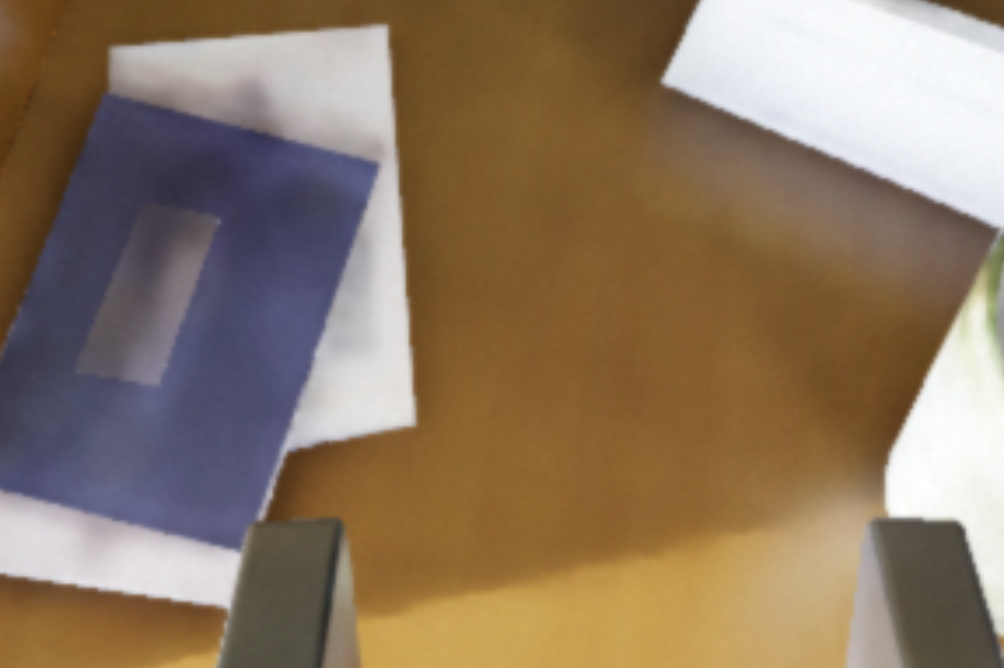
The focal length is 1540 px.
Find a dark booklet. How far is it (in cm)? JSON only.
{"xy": [134, 452], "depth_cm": 26.5}
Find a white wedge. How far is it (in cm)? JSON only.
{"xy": [778, 33], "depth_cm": 30.6}
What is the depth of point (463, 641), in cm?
26.1
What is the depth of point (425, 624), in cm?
26.1
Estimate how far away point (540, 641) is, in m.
0.263
